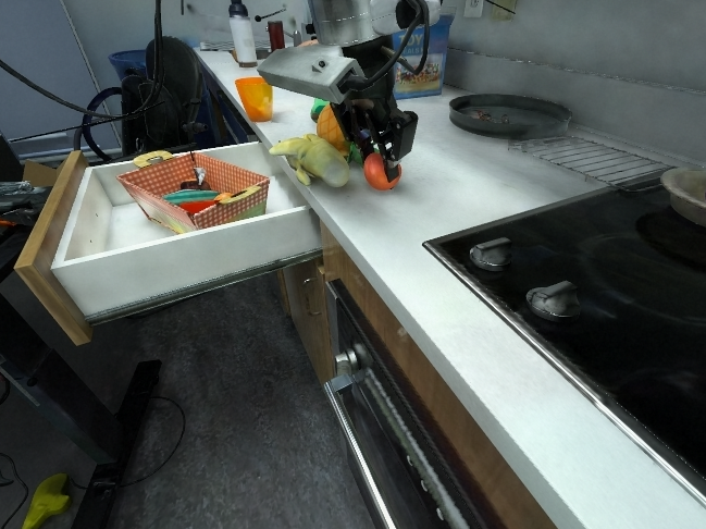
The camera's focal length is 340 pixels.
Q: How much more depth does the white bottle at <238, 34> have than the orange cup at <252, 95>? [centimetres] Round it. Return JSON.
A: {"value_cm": 56}
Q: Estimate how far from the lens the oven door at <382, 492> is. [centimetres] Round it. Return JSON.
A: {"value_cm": 46}
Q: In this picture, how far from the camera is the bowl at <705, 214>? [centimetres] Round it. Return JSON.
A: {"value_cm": 38}
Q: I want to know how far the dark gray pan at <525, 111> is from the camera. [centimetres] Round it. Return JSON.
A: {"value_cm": 81}
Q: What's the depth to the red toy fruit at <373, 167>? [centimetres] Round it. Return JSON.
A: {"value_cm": 47}
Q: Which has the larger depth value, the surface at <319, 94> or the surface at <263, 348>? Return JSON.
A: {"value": "surface at <263, 348>"}
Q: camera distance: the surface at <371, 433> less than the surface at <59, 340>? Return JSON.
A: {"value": true}
